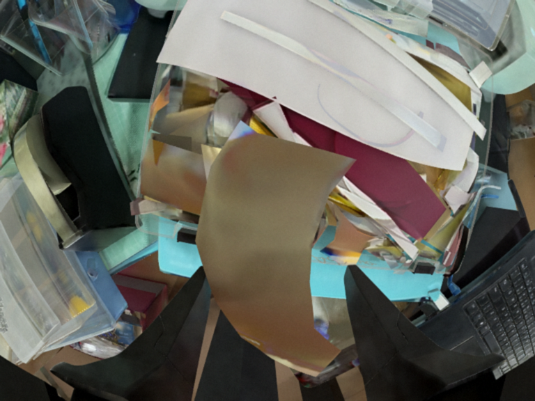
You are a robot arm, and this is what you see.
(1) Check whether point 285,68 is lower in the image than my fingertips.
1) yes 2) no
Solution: 2) no
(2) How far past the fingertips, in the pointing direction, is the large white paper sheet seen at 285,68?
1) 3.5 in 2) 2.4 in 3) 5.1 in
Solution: 3) 5.1 in
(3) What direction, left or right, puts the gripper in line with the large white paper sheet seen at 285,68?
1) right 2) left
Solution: 1) right
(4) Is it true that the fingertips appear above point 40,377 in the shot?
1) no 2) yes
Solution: 2) yes
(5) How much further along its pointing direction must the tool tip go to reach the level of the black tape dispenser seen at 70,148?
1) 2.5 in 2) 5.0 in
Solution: 2) 5.0 in
